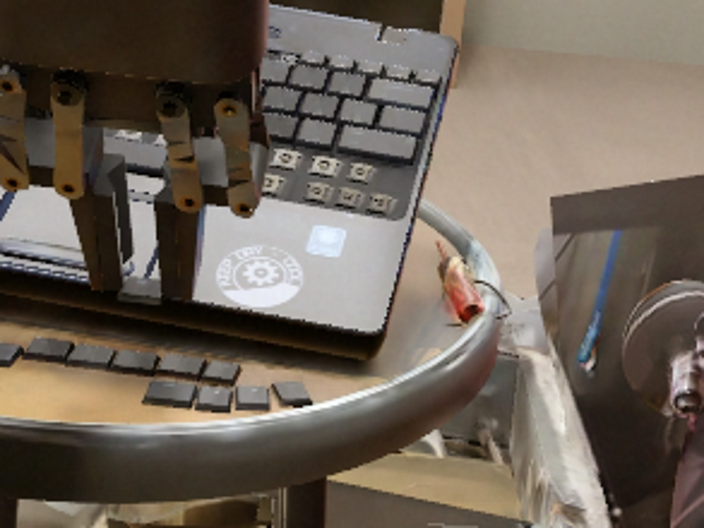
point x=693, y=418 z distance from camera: 1.142 m.
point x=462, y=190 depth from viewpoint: 2.557 m.
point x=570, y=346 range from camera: 1.468 m.
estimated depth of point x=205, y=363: 0.636 m.
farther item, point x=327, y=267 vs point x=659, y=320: Point x=659, y=320.
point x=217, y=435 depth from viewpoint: 0.579 m.
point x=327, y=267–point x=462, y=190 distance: 1.911 m.
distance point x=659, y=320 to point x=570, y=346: 0.301 m.
